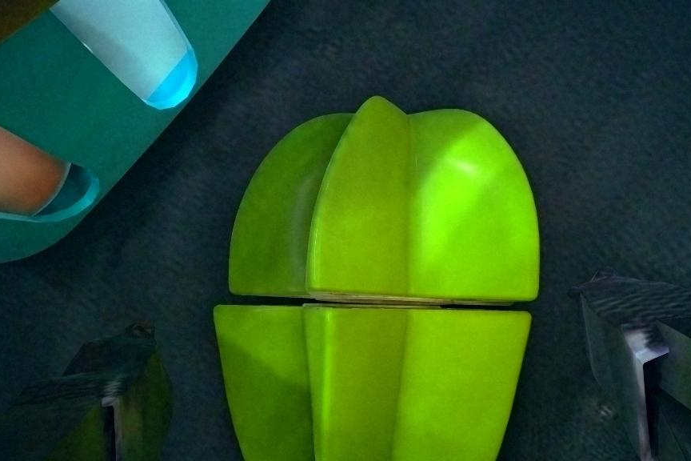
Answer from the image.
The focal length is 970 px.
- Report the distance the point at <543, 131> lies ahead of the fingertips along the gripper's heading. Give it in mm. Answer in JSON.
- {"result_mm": 35}
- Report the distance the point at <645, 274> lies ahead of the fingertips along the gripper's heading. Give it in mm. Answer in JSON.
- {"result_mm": 12}
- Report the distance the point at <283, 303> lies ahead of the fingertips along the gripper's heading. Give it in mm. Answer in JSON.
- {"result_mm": 24}
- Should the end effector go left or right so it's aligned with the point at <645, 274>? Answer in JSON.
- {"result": "right"}
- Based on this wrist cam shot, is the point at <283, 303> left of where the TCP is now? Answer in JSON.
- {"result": true}
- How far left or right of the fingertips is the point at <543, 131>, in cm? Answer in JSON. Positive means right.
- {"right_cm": 3.7}
